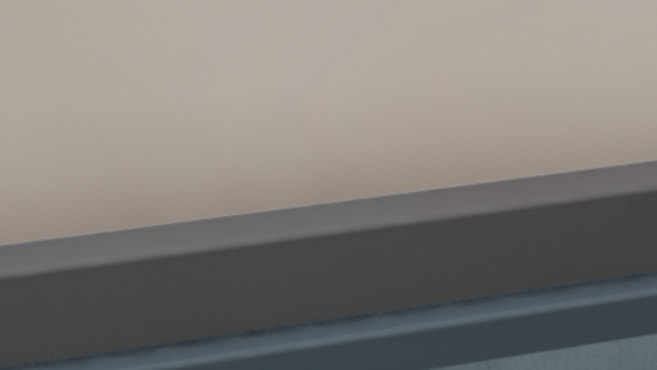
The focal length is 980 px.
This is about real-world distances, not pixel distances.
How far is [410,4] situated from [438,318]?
138 millimetres

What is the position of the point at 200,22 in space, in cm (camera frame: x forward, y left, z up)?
(35.2, 4.6, 5.9)

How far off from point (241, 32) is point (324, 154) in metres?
0.068

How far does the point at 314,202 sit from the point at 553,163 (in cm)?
10.6

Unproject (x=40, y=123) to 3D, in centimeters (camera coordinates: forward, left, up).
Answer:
(36.4, 10.8, 2.3)

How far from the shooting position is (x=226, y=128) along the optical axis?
382 mm

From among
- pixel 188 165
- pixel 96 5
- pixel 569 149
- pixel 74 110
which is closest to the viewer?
pixel 96 5

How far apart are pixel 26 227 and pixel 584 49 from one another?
9.24 inches

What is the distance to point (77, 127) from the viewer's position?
0.369 m

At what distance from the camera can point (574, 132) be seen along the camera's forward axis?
0.418 meters

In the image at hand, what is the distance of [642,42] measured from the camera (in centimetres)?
39.4

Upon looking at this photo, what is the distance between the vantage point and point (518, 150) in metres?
0.420

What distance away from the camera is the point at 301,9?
1.176 feet

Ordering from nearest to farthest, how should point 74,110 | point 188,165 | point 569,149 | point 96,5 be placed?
point 96,5 → point 74,110 → point 188,165 → point 569,149

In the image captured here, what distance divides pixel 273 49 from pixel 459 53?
0.075m

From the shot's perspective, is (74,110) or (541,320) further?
(541,320)

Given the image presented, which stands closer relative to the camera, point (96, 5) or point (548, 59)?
point (96, 5)

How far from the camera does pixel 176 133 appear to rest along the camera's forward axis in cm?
37.8

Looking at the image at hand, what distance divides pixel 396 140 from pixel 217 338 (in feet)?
0.370

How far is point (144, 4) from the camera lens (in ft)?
1.126

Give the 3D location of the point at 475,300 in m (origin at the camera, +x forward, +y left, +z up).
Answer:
(0.432, -0.065, -0.051)

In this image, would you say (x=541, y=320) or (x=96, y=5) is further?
(x=541, y=320)

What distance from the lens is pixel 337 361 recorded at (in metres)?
0.423
